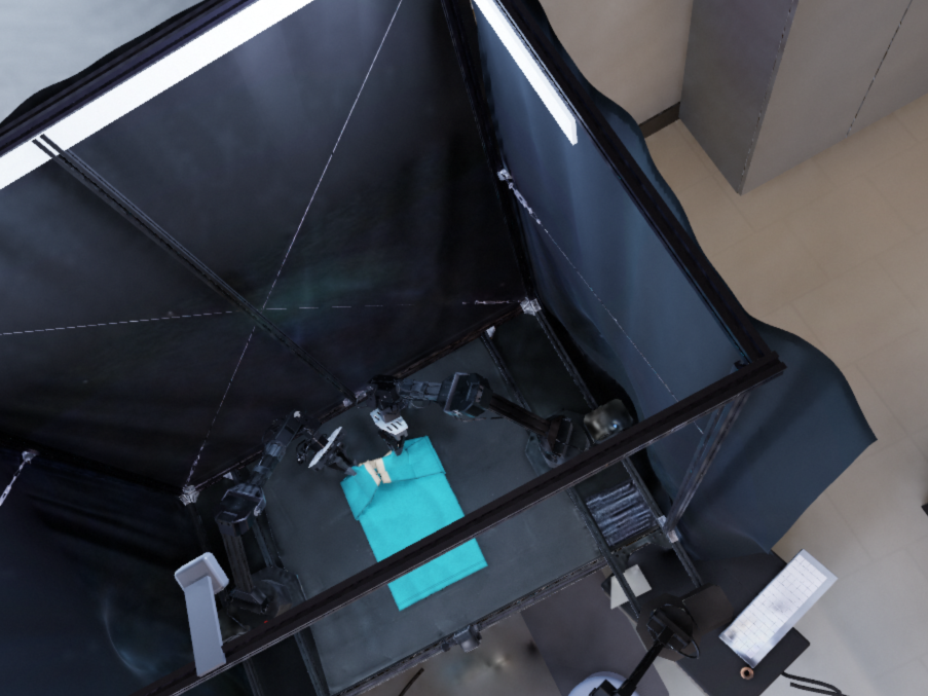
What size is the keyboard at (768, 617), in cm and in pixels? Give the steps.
True size ≈ 34.3 cm
Opposite edges: (735, 652), (821, 562)
Apparent size = √((821 - 735)² + (652 - 562)²) = 124 px
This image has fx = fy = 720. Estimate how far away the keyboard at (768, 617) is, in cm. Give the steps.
Depth = focal length · true size / apparent size = 720 · 34.3 / 124 = 199.2 cm
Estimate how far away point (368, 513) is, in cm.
205.8
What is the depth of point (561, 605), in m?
2.614
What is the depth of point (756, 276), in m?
2.766
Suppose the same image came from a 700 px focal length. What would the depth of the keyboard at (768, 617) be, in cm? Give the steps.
Depth = focal length · true size / apparent size = 700 · 34.3 / 124 = 193.6 cm
